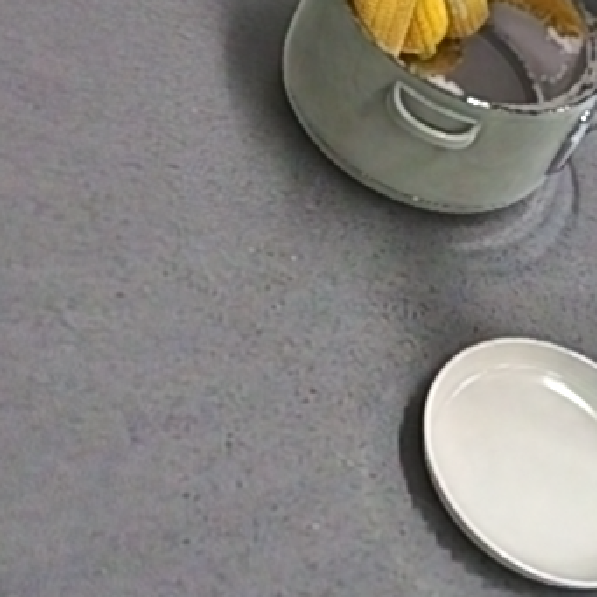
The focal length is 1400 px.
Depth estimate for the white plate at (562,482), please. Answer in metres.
1.013

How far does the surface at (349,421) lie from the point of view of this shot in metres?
0.990

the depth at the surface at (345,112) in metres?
1.073

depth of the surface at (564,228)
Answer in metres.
1.180

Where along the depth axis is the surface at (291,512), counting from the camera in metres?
0.931

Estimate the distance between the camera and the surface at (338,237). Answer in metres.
1.091

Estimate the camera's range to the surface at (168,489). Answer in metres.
0.911

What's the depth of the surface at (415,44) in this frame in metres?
1.144

